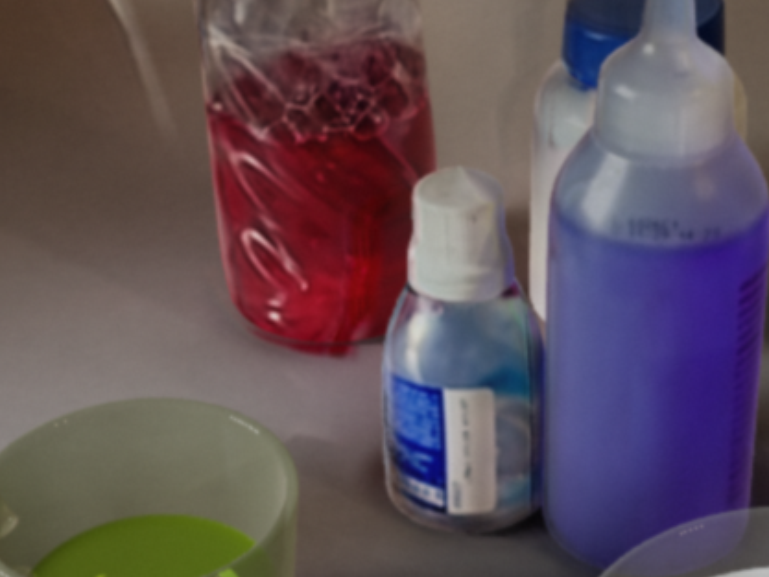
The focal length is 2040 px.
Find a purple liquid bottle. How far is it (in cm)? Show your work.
Location: (615, 251)
Edge pixels: (546, 346), (761, 351)
Apparent span = √((761 − 546)² + (351 − 346)²) = 215 px
Real span ≈ 4.7 cm
Distance = focal length × real span / apparent span = 2040 × 4.7 / 215 = 44.6 cm
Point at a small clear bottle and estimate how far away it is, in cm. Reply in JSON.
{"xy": [465, 430], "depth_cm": 46.4}
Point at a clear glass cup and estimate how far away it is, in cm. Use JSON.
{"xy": [70, 533], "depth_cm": 44.8}
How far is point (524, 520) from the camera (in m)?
0.48
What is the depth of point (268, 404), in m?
0.53
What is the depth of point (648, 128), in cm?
41.1
